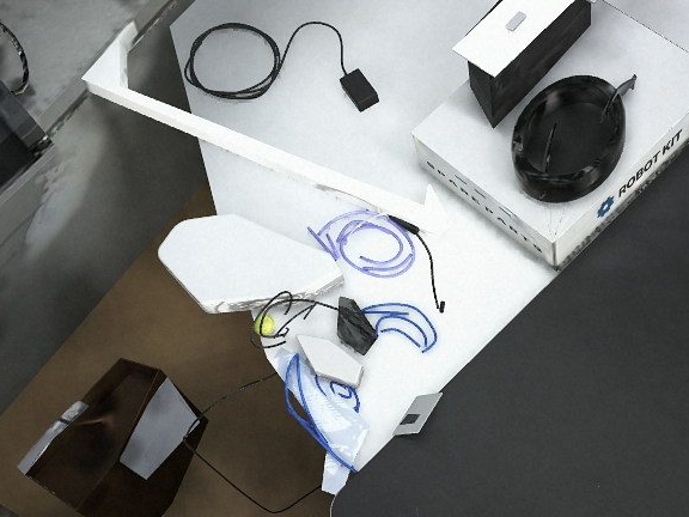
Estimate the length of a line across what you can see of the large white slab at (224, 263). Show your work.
Actual size ≈ 26.9 cm
Edge pixels: (169, 272), (319, 250)
Apparent size = √((319 − 169)² + (272 − 250)²) = 152 px
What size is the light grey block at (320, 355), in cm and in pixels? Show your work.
Actual size ≈ 13.8 cm
Edge pixels: (295, 335), (359, 385)
Apparent size = √((359 − 295)² + (385 − 335)²) = 81 px
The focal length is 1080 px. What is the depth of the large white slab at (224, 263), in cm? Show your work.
Distance = focal length × actual size ÷ apparent size = 1080 × 26.9 ÷ 152 = 191.1 cm
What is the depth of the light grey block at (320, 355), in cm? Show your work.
Distance = focal length × actual size ÷ apparent size = 1080 × 13.8 ÷ 81 = 184.0 cm
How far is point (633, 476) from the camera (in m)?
1.588
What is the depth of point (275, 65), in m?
2.113
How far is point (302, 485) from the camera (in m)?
2.462
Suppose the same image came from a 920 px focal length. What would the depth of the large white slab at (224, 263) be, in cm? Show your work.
Distance = focal length × actual size ÷ apparent size = 920 × 26.9 ÷ 152 = 162.8 cm
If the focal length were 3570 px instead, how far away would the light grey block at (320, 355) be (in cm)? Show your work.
Distance = focal length × actual size ÷ apparent size = 3570 × 13.8 ÷ 81 = 608.2 cm
